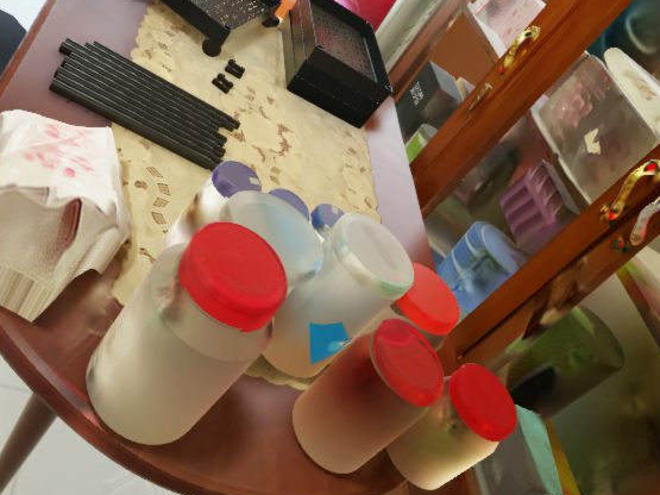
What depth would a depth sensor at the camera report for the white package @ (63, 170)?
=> about 67.4cm
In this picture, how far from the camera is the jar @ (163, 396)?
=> about 54.5cm
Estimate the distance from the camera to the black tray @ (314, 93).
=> about 129.6cm
